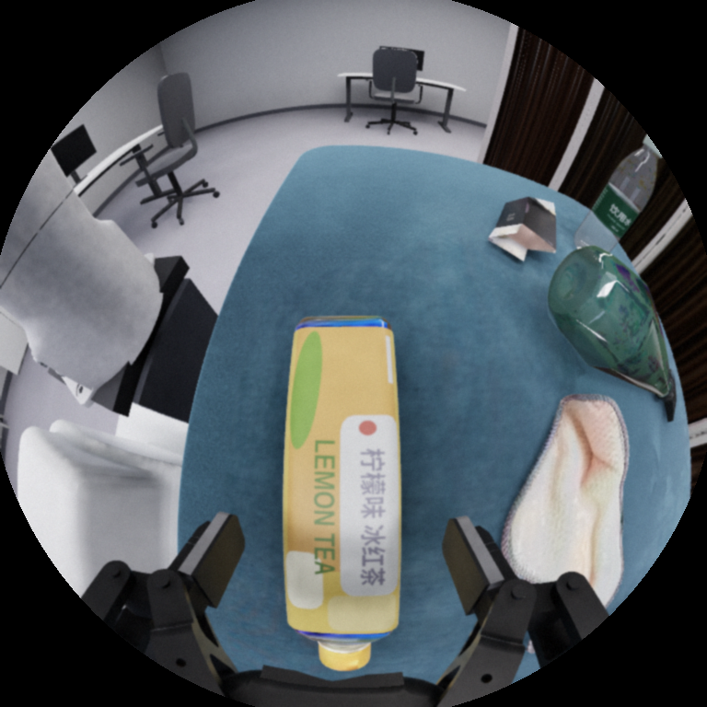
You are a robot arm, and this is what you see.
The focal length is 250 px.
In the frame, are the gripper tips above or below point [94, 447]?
below
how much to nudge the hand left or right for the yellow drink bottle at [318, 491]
left by 0.010m
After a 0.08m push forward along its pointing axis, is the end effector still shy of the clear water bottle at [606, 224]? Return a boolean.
true
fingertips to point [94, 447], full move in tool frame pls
left by 0.349m, down by 0.066m, forward by 0.103m
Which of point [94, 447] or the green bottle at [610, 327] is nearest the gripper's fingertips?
the green bottle at [610, 327]
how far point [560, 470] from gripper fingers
approx. 0.175m
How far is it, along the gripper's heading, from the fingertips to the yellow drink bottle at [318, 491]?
approx. 0.011m
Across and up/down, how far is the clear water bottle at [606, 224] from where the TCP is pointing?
right by 0.350m, up by 0.239m
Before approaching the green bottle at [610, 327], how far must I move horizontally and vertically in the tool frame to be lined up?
right by 0.192m, up by 0.090m
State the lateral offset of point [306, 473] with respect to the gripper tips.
left by 0.016m
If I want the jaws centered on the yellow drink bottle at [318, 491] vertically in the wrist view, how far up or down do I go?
up by 0.014m
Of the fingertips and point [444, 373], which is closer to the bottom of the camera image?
the fingertips
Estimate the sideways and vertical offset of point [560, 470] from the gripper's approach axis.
right by 0.167m, down by 0.023m
